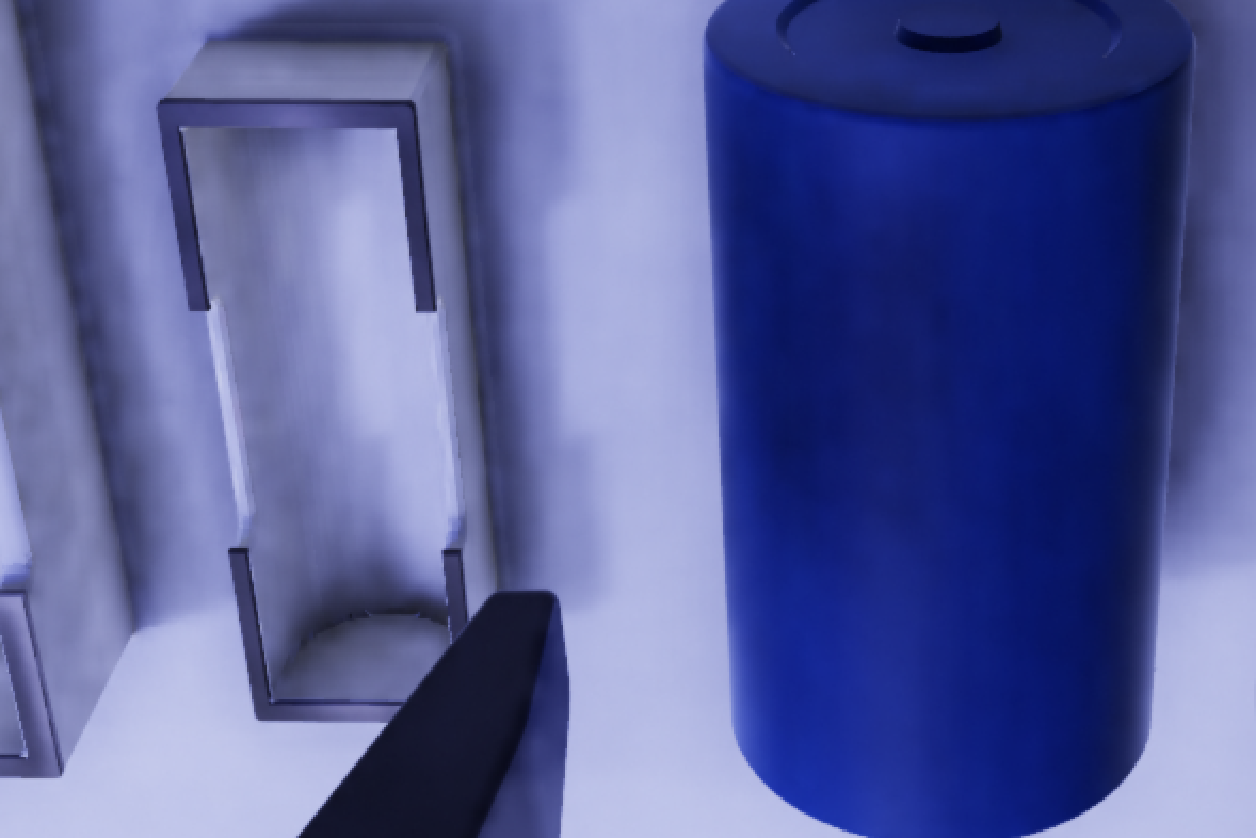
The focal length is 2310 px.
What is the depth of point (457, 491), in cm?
18.1
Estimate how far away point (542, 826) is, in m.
0.140
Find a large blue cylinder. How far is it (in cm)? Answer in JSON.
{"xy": [866, 256], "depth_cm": 14.5}
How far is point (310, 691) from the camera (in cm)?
18.8
